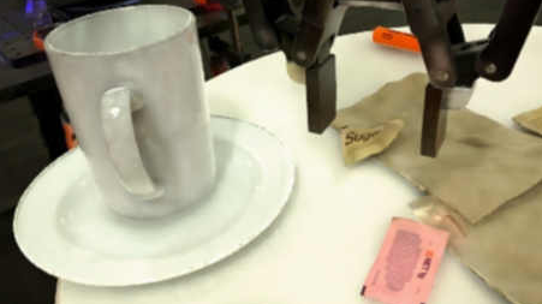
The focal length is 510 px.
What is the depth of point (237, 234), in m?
0.311
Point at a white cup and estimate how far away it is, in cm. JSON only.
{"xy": [123, 91], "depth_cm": 26.7}
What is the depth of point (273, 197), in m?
0.339
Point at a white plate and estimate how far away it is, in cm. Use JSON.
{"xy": [250, 179], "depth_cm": 37.7}
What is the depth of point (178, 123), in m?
0.313
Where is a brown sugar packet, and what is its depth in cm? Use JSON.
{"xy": [367, 143], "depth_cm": 39.1}
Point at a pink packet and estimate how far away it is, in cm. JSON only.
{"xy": [418, 250], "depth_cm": 29.6}
